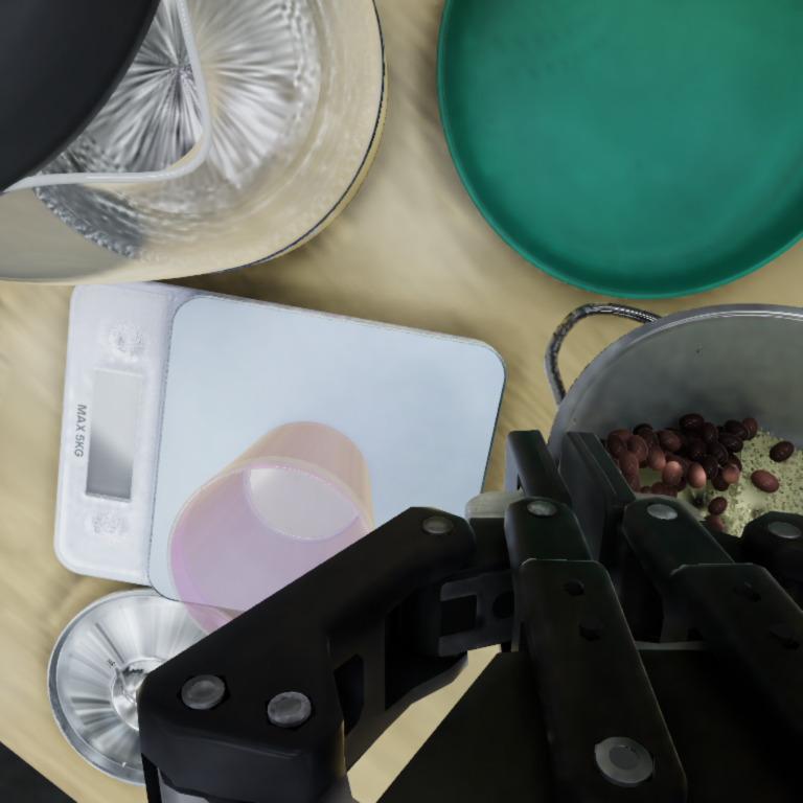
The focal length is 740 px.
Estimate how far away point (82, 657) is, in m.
0.39
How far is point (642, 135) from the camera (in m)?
0.32
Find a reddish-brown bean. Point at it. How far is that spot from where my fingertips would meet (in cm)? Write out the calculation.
Where the fingertips would meet: pixel (548, 471), depth ≈ 17.1 cm
Reddish-brown bean: pixel (694, 435), depth ≈ 21.8 cm
Ahead = object depth − fingertip depth = 21.8 − 17.1 = 4.7 cm
Right of the fingertips ≈ 5.3 cm
Down from the fingertips ≈ -0.6 cm
Straight-line distance = √(ahead² + right² + down²) = √(4.7² + 5.3² + (-0.6)²) = 7.1 cm
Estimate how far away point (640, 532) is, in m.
0.12
